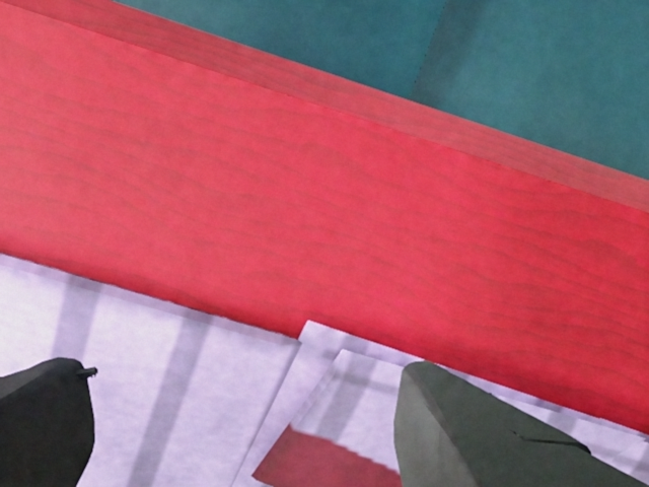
(1) Pixel x=262, y=366 or pixel x=312, y=61: which one is nearer the camera?
Solution: Pixel x=262, y=366 is closest.
(2) Roughly how far is pixel x=118, y=60 from pixel x=312, y=61 in the actual scene?
Solution: Roughly 9.3 cm in a straight line.
(3) Distance of pixel x=86, y=314 from the lens?
Solution: 16.4 cm, roughly.
